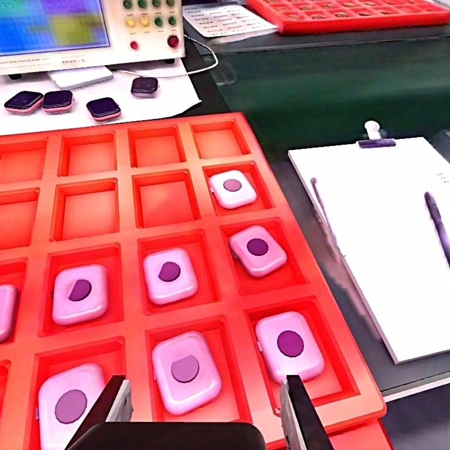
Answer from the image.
Query: Distance from the jaw tips to the rounded square block at (84,303) along the approach axis? A rough figure will do. Write numbers in words.
Result: Twelve centimetres
Query: teleop check: sideways distance from claw to the rounded square block at (84,303)? A rough figure will do. Write numbers in words.
Result: Nine centimetres to the left
Query: Does the direction the gripper faces take it within 1.1 centimetres of the spot at (200,295)?
Result: Nope
Query: the move, not forward, that aims the claw at the spot at (44,202)? A rough figure will do. Write numbers in words.
Result: Sixteen centimetres to the left, five centimetres up
Query: Looking at the image, how far left or right of the fingertips is the spot at (416,252)? A rough figure will do. Write numbers in words.
Result: Twenty-one centimetres to the right
